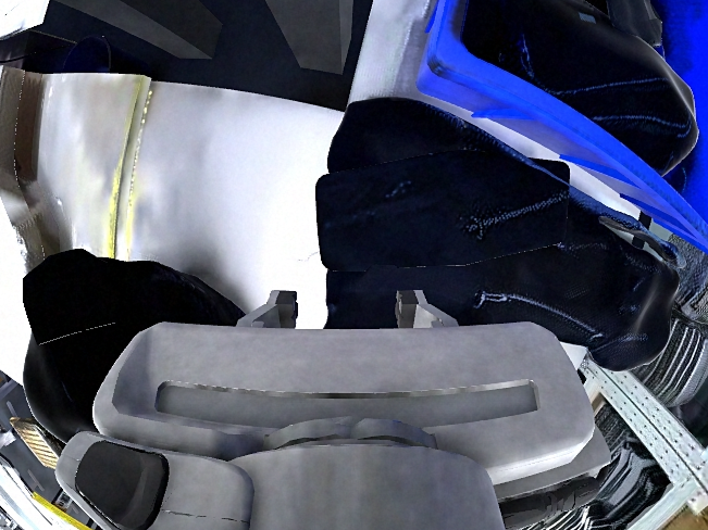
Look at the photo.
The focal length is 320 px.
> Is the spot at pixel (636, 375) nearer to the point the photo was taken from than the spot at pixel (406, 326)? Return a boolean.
False
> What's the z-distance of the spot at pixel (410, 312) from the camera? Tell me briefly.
Estimated at 17 centimeters.
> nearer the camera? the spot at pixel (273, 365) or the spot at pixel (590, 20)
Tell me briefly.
Should be the spot at pixel (273, 365).
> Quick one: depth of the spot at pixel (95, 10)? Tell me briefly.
It's roughly 38 centimeters from the lens.
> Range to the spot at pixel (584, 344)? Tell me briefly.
The depth is 39 centimeters.
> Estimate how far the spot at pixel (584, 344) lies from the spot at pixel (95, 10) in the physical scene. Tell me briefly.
Straight line: 115 centimeters.
